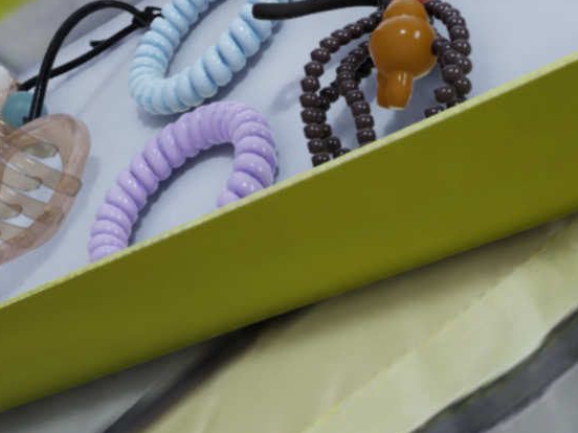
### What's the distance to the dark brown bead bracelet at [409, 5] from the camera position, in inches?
7.9 inches

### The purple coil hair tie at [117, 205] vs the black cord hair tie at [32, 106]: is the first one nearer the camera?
yes

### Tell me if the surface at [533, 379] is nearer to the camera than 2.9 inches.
no

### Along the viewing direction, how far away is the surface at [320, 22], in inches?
10.5 inches

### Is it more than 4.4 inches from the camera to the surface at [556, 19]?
yes

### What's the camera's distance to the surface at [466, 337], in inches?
7.0 inches

